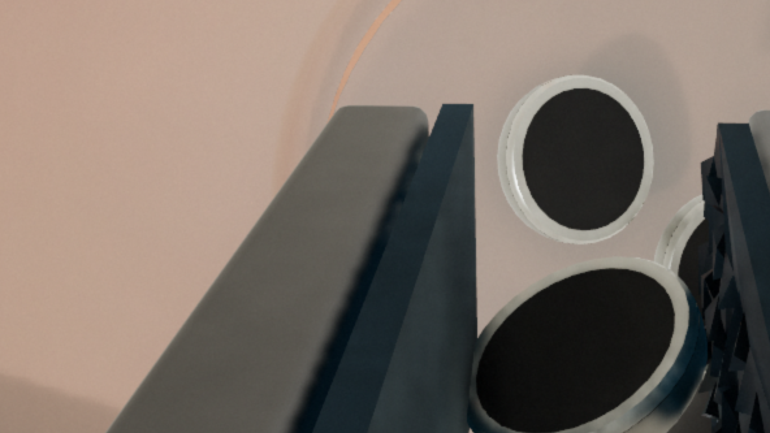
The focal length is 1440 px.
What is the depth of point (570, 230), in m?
0.138
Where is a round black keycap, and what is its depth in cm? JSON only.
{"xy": [596, 342], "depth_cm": 9.2}
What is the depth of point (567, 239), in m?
0.138
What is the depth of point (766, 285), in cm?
6.7
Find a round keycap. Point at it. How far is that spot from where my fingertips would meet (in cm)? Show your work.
Where the fingertips would meet: at (587, 248), depth ≈ 9.6 cm
Round keycap: at (563, 130), depth ≈ 13.9 cm
Ahead = object depth - fingertip depth = 13.9 - 9.6 = 4.3 cm
Right of the fingertips ≈ -0.3 cm
Down from the fingertips ≈ -0.8 cm
Distance = √(ahead² + right² + down²) = √(4.3² + (-0.3)² + (-0.8)²) = 4.4 cm
